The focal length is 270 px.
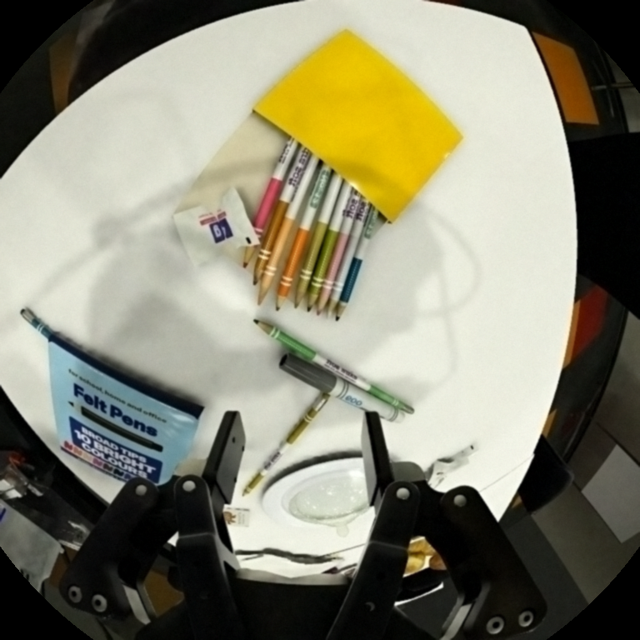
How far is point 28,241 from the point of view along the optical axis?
4.97 inches

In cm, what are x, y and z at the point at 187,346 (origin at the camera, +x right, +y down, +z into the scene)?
(-10.2, 2.0, 19.1)

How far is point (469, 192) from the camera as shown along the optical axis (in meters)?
0.18

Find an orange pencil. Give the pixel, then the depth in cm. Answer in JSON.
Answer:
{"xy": [288, 277], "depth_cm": 17.6}

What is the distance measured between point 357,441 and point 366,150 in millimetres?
264

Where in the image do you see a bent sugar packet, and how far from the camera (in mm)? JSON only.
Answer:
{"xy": [209, 234], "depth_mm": 157}

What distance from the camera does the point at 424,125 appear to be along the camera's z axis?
0.14 m

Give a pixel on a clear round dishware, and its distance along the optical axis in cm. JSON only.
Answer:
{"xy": [316, 502], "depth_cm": 26.5}

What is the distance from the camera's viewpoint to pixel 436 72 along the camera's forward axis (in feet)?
0.44

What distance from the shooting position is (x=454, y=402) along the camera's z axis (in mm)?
269

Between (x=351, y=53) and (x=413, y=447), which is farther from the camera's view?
(x=413, y=447)

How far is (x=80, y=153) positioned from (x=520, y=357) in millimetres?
482

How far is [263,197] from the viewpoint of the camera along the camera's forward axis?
15.9 cm

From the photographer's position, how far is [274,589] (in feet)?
0.14

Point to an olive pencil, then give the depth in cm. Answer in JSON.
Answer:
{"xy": [319, 237], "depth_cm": 16.9}

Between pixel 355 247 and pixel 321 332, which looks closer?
pixel 355 247

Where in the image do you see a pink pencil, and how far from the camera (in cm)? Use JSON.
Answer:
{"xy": [285, 162], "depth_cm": 14.6}

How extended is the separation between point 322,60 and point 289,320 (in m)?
0.19

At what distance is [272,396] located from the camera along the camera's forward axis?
0.728 ft

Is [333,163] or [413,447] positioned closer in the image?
[333,163]

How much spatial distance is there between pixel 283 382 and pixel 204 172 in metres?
0.17

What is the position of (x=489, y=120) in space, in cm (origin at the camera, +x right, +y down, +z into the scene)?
(14.6, -17.2, 15.5)
